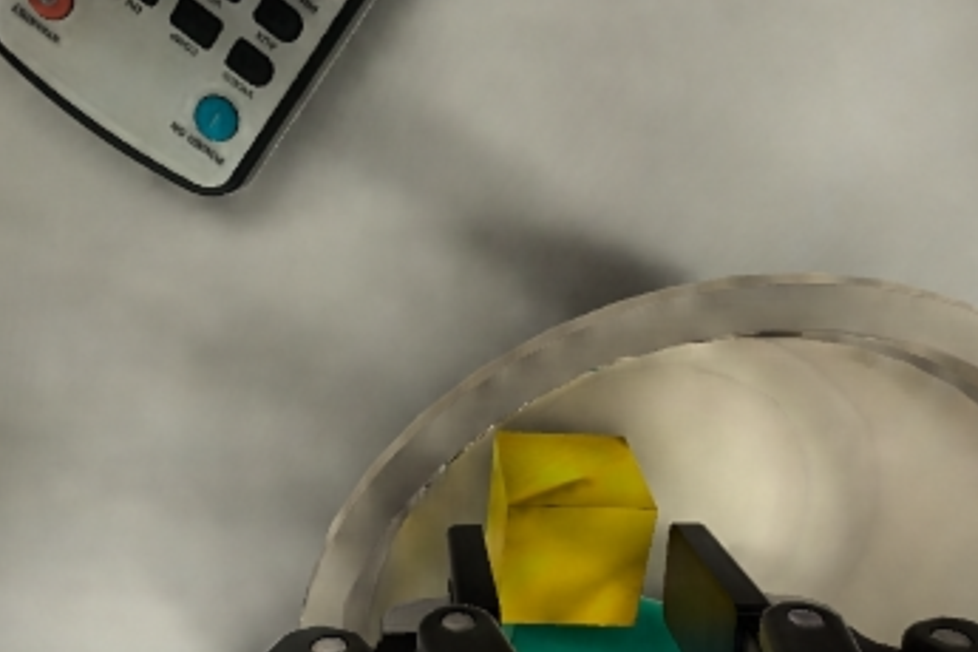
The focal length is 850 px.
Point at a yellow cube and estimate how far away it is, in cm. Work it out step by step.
Position in the image: (599, 545)
Edges: (567, 623), (574, 433)
Size in pixels = √((574 − 567)² + (623 − 433)²) = 190 px
Physical size ≈ 4.0 cm
Distance from the camera = focal length × physical size ÷ size in pixels = 850 × 4.0 ÷ 190 = 17.9 cm
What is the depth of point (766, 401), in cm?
19.1
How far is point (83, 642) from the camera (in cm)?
22.3
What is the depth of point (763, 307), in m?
0.121
